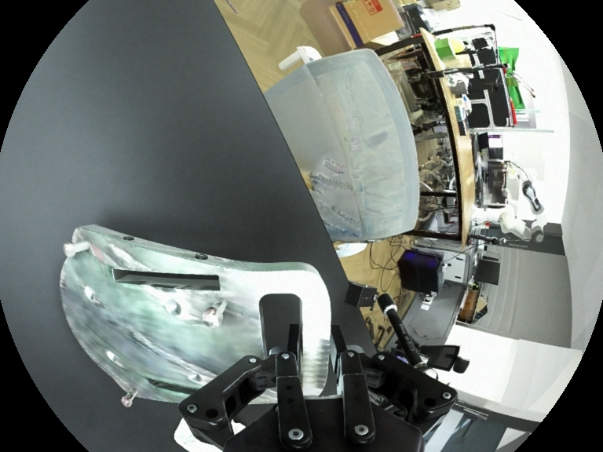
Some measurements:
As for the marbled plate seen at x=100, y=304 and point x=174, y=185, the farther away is point x=174, y=185.
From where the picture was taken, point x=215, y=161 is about 0.238 meters away.
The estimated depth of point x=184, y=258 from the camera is 0.124 meters.
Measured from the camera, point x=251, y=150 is 0.267 meters away.
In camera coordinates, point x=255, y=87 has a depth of 0.256 meters.
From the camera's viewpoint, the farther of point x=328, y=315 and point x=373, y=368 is point x=328, y=315.
